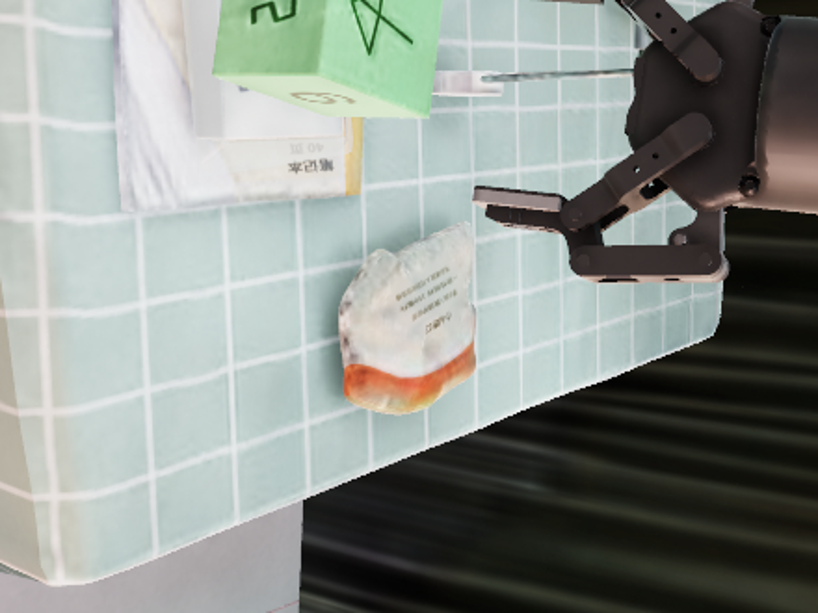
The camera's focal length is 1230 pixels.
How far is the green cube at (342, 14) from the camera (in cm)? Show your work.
Actual span ≈ 9.4 cm
Endpoints: (221, 1), (440, 26)
Span in pixels = √((440 - 221)² + (26 - 1)²) = 220 px
Depth = focal length × actual span / span in pixels = 1230 × 9.4 / 220 = 52.6 cm
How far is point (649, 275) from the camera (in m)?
0.471
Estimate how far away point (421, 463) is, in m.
1.536
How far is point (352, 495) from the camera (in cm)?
160.0
